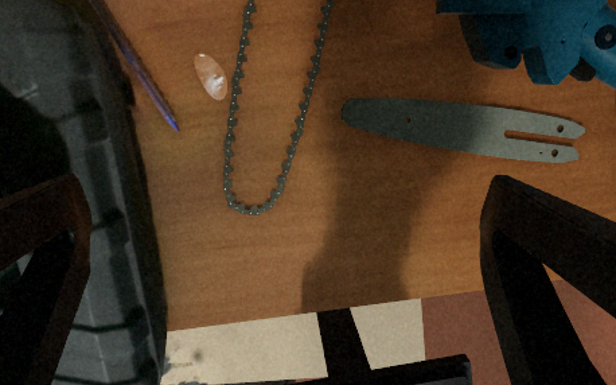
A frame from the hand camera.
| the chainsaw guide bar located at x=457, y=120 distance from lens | 34.6 cm |
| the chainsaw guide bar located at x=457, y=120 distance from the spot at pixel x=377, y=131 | 6.5 cm |
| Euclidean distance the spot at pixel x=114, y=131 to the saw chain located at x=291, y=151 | 13.0 cm |
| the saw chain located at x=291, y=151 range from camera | 34.3 cm |
